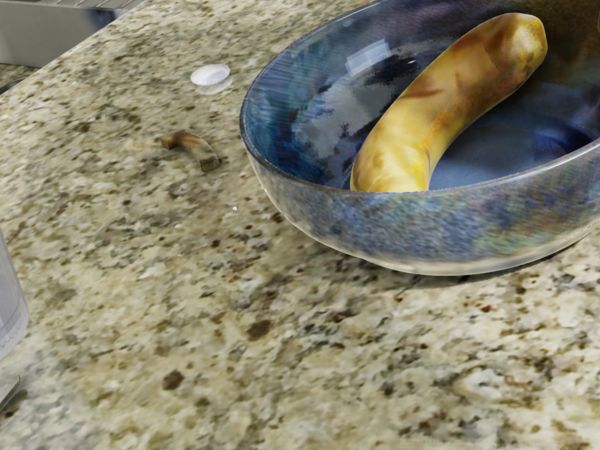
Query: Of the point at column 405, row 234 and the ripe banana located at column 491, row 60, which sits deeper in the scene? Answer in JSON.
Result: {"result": "ripe banana located at column 491, row 60"}
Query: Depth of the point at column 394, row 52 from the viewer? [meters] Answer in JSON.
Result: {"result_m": 0.54}
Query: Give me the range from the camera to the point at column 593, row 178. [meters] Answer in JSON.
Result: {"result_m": 0.39}
